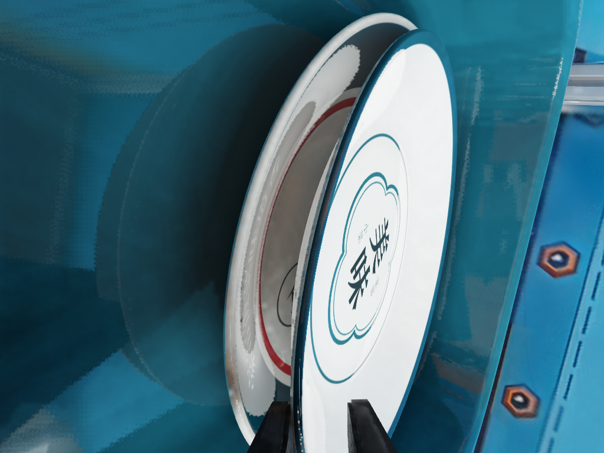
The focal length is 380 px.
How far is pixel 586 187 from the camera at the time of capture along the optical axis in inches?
18.50

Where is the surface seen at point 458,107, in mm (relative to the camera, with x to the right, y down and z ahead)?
(96, -73, 231)

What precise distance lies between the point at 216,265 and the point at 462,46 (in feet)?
0.579

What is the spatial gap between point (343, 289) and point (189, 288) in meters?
0.060

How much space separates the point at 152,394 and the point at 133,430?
0.010 metres

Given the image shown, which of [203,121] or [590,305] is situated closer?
[203,121]

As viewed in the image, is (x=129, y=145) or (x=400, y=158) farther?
(x=400, y=158)

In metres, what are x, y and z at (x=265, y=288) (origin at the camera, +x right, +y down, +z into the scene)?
(-0.013, 0.021, 0.128)

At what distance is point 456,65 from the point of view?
0.215 metres

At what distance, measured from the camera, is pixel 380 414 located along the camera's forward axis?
0.594 ft

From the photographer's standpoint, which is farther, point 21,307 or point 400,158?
point 400,158

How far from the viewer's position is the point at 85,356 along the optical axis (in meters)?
0.088

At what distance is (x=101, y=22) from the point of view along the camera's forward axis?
0.248 feet

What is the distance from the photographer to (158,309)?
0.102 meters

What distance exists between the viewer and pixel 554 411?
478 mm

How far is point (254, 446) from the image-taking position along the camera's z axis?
77 millimetres

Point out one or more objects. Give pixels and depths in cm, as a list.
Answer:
- white plate [388,214]: 17.8 cm

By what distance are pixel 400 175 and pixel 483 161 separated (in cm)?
7.8
